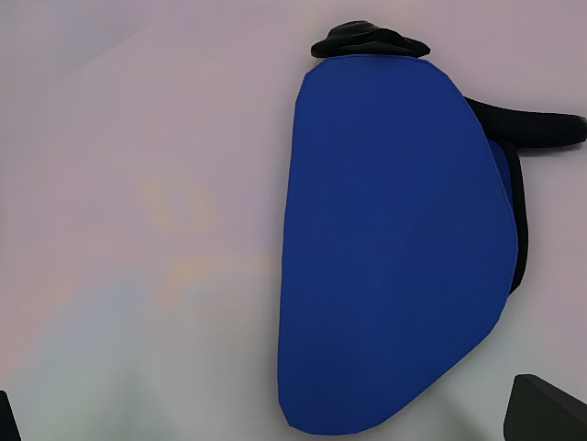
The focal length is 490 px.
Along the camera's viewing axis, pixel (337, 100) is 6.7 inches out.
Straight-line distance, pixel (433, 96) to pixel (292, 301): 3.3 inches.
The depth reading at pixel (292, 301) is 6.2 inches.
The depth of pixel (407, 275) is 5.8 inches.
